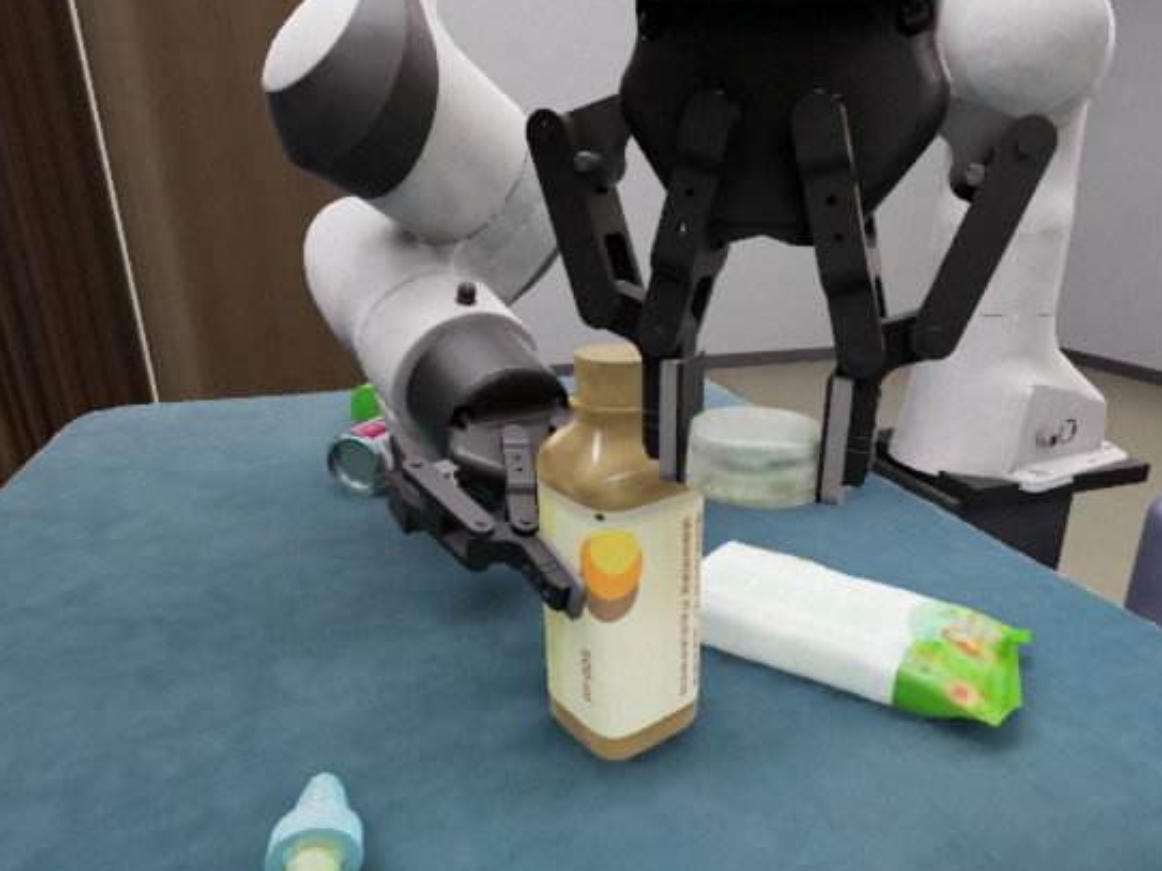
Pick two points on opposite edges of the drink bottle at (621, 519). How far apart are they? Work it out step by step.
Real span: about 18.2 cm
Opposite edges: (612, 344), (634, 755)
Span in the image = sqrt((634 - 612)^2 + (755 - 344)^2) = 412 px
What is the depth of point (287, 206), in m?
1.434
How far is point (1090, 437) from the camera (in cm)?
74.5
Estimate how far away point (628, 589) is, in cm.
33.1
